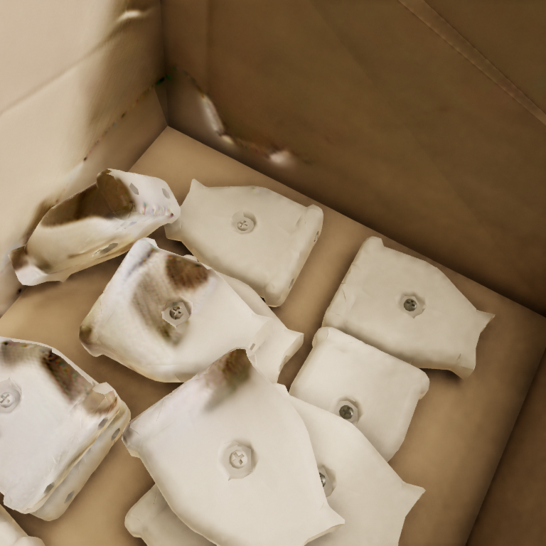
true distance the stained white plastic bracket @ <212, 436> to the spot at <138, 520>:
0.04 metres.
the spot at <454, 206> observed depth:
0.19 metres.
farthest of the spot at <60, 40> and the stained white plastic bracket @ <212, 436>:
The spot at <60, 40>.
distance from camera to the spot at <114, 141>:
0.21 metres.
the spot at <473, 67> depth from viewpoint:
0.15 metres.
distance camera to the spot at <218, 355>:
0.16 metres.
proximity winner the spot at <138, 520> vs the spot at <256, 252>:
The spot at <138, 520>.
